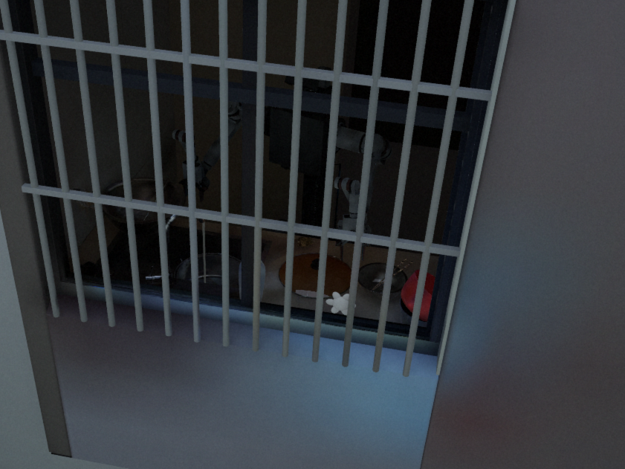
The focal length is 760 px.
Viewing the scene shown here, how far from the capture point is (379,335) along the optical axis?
257.1 centimetres

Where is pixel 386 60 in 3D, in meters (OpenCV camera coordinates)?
(0.416, -0.973, 4.241)

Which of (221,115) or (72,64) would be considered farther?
(72,64)

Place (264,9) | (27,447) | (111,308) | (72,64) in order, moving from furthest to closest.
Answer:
(27,447) → (111,308) → (72,64) → (264,9)

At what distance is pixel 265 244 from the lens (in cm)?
334.6

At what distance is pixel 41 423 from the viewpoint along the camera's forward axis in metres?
3.173

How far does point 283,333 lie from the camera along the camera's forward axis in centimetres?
264.6

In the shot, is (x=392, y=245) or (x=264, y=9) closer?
(x=264, y=9)

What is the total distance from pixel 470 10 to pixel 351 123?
2546mm

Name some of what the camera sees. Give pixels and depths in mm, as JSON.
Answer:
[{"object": "window", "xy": [475, 140], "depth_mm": 2218}]

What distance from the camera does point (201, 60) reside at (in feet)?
7.070

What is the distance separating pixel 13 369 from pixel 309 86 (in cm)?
168.7

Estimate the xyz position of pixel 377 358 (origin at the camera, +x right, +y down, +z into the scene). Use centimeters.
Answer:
(22.8, 43.2, 262.7)

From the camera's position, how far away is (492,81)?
2103mm

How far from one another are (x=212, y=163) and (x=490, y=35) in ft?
6.218

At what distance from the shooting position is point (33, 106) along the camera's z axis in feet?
7.987

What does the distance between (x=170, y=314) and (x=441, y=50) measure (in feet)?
7.509

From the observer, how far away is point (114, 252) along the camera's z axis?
3273 millimetres
